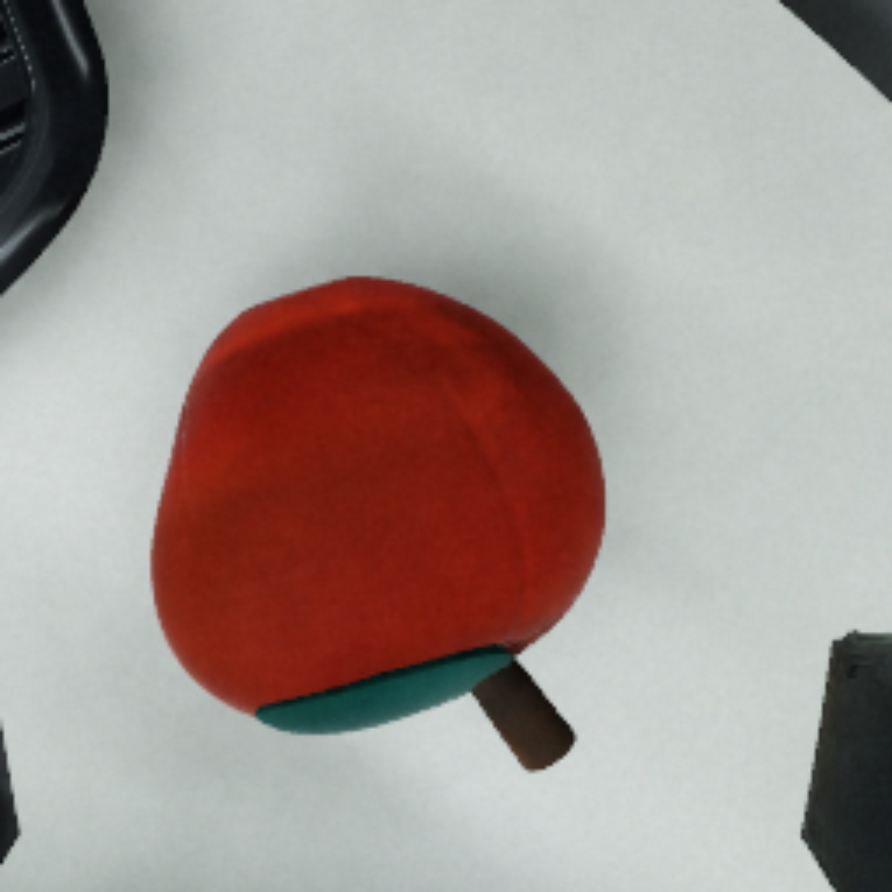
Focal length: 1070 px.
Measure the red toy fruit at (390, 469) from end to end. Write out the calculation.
Real span ≈ 7.2 cm
Edges: (349, 730), (420, 287)
Span in pixels = √((420 − 349)² + (730 − 287)²) = 449 px
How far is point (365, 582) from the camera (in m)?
0.15
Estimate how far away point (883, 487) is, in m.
0.23
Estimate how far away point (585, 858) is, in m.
0.26
